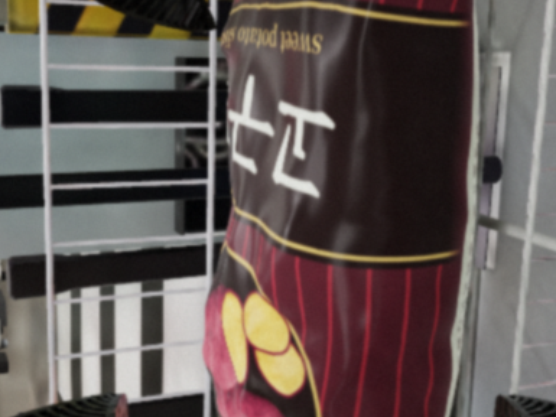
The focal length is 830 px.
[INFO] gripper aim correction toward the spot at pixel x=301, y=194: Left: 0.002m / up: 0.031m.
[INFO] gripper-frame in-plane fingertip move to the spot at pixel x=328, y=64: Right: 0.005m / up: 0.065m.
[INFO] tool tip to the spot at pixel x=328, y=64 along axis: 0.033m.
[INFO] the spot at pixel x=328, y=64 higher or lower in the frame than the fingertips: Higher.
